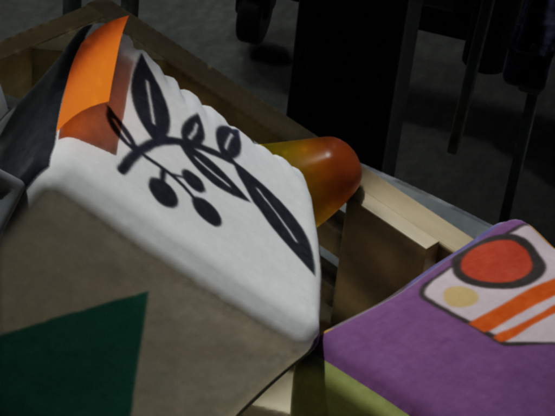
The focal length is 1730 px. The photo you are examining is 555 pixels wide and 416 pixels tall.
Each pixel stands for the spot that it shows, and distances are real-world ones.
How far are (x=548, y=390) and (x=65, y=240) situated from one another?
4.38 inches

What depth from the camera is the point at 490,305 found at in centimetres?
40.6

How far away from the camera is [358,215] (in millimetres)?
488

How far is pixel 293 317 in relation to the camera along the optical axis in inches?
15.27

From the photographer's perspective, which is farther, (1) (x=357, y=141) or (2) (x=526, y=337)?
(1) (x=357, y=141)

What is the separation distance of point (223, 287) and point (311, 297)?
0.027m

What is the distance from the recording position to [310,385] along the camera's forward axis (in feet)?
1.311

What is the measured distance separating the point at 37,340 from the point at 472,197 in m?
1.466

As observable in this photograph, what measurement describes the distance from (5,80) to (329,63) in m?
0.446

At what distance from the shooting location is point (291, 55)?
6.622 feet

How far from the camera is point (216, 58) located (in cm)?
199.9

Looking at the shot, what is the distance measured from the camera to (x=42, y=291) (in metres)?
0.382

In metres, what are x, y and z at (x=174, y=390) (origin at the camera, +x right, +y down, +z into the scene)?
(-0.024, 0.042, 0.395)

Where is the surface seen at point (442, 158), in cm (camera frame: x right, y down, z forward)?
(17.9, -5.3, 188.2)

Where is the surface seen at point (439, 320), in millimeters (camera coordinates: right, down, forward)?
(38, 26, 404)

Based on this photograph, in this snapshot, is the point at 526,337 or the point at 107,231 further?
the point at 526,337

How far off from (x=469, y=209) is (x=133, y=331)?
1448mm

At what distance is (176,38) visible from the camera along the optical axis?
2.025 meters

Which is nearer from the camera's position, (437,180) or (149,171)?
(149,171)

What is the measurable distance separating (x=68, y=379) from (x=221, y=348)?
1.43 inches

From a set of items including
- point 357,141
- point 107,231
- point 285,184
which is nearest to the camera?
point 107,231

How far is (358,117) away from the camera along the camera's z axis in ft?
3.212

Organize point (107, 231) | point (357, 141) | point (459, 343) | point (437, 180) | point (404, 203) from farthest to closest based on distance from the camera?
point (437, 180)
point (357, 141)
point (404, 203)
point (459, 343)
point (107, 231)
